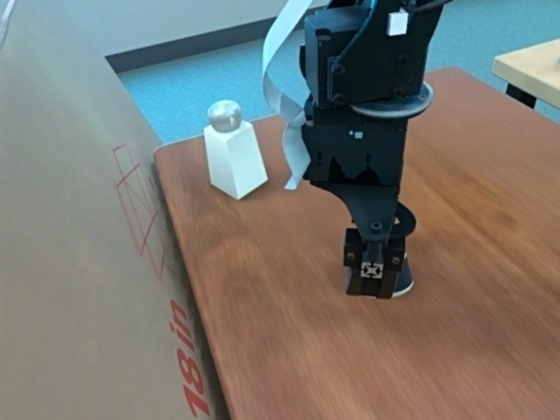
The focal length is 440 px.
- How far does point 102,394 lie from the point of view of this shot?
a: 25 centimetres
b: 42 centimetres
c: 9 centimetres
d: 15 centimetres
- d
- Work out whether point 456,254 or point 439,2 is the more distant one.
a: point 456,254
b: point 439,2
- a
- Find which of point 271,161 and point 354,252 lies farther from the camera.
a: point 271,161
b: point 354,252
- a
